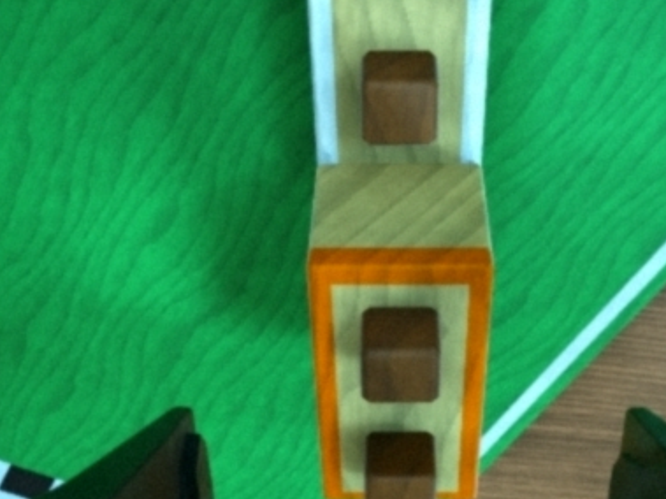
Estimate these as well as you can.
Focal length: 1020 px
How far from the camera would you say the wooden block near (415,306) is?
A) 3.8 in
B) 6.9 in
B)

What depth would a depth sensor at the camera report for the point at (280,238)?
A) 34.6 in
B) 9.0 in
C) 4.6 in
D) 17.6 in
B)

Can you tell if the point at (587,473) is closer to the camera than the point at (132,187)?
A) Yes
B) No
B)

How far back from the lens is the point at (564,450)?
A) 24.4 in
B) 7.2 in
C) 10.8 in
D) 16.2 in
C)

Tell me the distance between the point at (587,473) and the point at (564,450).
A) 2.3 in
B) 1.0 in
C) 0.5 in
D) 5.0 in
C)

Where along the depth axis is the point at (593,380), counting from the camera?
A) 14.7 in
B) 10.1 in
B)

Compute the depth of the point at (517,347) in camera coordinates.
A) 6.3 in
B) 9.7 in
B)

